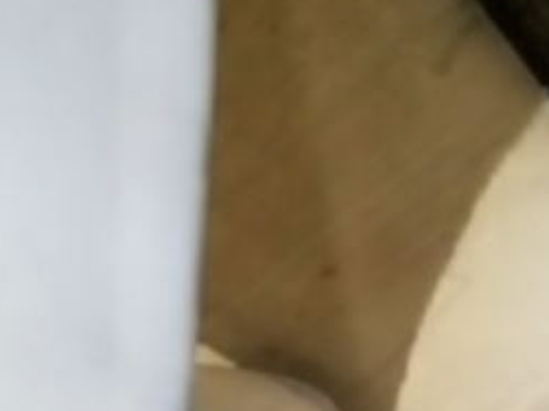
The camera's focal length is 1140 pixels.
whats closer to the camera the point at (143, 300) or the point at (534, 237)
Pretty sure it's the point at (143, 300).
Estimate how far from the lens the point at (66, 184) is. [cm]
The depth is 11.7 cm.
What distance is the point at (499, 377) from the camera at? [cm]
About 28.4 cm.
